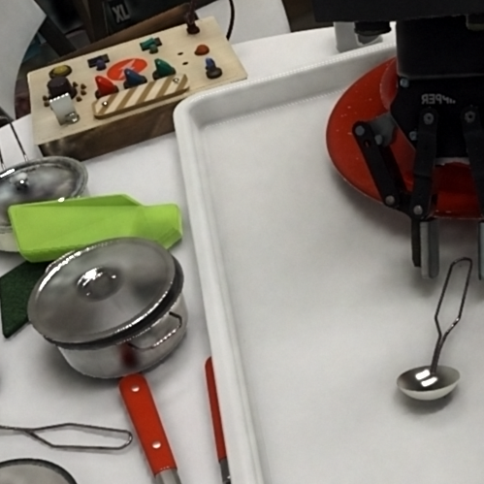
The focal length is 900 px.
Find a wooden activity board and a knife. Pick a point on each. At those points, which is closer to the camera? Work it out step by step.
Wooden activity board: pixel (73, 91), depth ≈ 83.2 cm
Knife: pixel (161, 462), depth ≈ 51.9 cm
Compare the depths: 51.9 < 83.2
Closer: knife
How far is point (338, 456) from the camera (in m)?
0.508
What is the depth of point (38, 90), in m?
0.854
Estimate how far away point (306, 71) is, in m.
0.796
